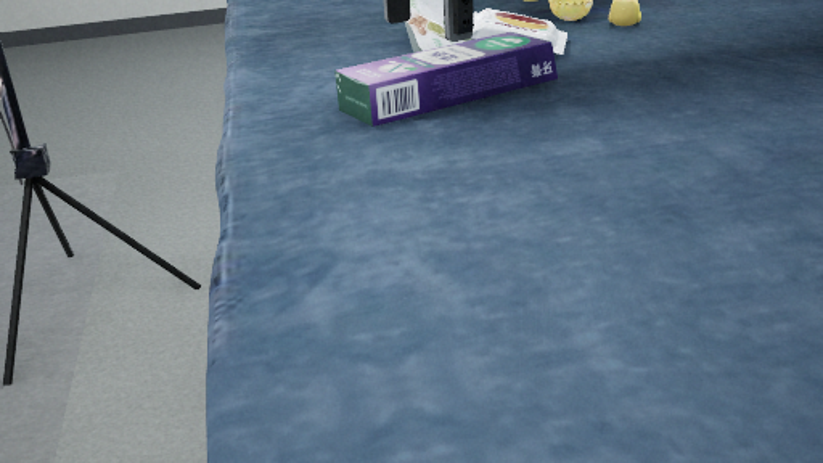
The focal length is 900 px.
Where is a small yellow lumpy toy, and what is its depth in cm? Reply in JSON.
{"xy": [622, 13], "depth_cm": 93.0}
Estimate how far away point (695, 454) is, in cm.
33.0
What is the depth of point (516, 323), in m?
0.420
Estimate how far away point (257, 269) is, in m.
0.490
